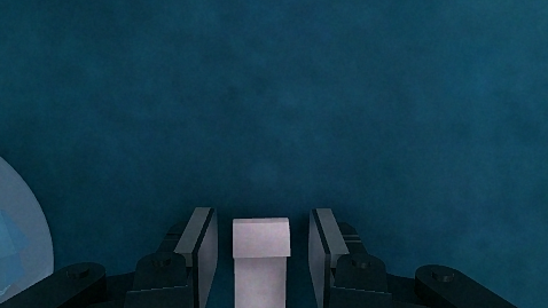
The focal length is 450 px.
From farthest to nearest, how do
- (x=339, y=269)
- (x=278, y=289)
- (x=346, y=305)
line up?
(x=278, y=289) → (x=339, y=269) → (x=346, y=305)

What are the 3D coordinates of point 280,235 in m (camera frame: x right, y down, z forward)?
(0.002, 0.027, 0.150)

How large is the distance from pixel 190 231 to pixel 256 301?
0.166 ft

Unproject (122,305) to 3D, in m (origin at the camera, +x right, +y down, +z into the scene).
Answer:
(-0.036, 0.036, 0.106)

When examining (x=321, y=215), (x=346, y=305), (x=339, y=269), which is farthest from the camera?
(x=321, y=215)

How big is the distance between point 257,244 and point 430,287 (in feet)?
0.204

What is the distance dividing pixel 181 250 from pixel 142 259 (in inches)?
0.44

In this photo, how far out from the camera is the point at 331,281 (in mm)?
119

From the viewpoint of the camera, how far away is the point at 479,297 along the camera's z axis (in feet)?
0.325

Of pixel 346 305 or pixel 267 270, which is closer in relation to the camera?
pixel 346 305

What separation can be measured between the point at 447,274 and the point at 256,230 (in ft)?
0.213

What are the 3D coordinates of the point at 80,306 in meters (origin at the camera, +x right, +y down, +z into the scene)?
(-0.043, 0.034, 0.099)

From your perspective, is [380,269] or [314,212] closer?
[380,269]

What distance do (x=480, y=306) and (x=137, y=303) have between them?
0.071 m

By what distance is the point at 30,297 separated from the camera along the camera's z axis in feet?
0.317

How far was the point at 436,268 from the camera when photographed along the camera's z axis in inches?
4.25

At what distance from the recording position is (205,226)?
137mm

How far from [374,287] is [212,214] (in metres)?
0.062

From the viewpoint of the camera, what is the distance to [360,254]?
114mm

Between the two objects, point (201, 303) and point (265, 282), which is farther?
point (265, 282)

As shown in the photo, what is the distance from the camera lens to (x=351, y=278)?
10.6cm

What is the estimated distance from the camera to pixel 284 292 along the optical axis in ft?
0.547

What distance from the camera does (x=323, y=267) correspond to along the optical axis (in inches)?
4.82
